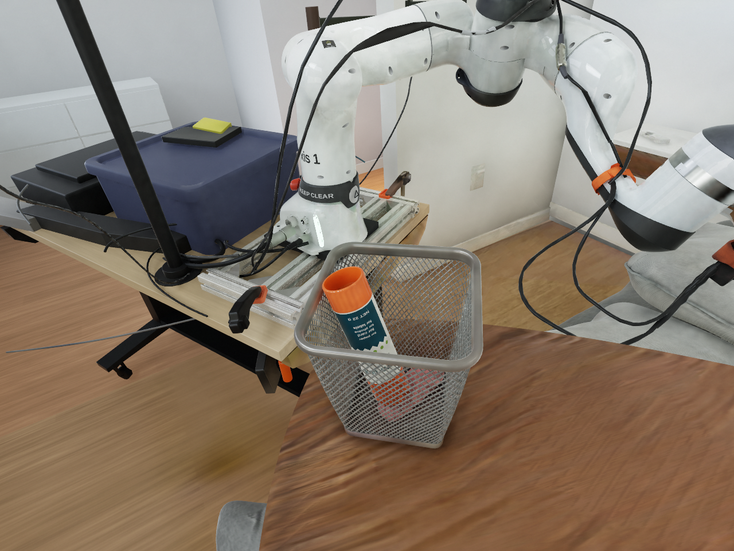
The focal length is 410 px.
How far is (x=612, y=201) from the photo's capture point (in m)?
0.612

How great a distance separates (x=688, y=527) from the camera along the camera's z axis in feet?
0.752

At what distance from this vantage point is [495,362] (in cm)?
32.7

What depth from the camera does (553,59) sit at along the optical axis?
0.658 metres

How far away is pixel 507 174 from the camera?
2135 millimetres

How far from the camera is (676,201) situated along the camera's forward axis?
0.534 meters

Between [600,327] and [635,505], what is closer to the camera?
[635,505]

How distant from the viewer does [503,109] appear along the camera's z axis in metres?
1.905

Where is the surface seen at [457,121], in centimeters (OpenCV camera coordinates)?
(40.0, -67.9, 179.6)

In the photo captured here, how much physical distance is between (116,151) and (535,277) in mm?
1827

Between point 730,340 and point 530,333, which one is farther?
point 730,340

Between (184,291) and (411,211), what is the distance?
56.5 cm

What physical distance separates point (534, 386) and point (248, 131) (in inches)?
42.49

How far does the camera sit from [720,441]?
265 mm

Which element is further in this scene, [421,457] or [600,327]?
[600,327]

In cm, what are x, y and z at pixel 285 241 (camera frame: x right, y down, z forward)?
(-17.8, -7.5, 89.1)

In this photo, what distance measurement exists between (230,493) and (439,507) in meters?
1.234
